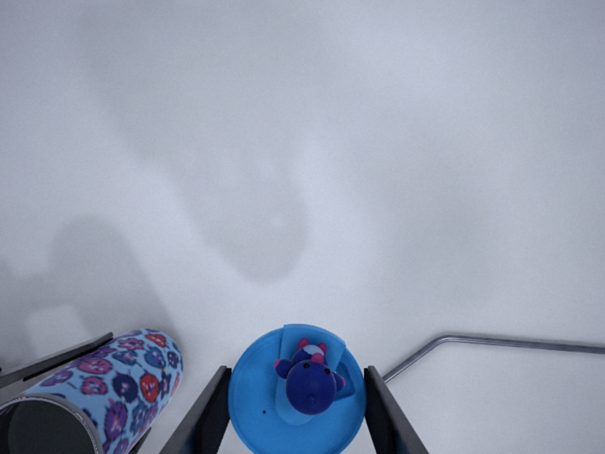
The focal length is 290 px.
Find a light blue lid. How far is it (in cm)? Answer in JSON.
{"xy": [292, 377], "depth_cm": 12.8}
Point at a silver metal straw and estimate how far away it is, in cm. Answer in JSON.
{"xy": [444, 340], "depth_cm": 27.3}
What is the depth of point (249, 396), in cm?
16.6
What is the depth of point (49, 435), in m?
0.205
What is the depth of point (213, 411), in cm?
13.8
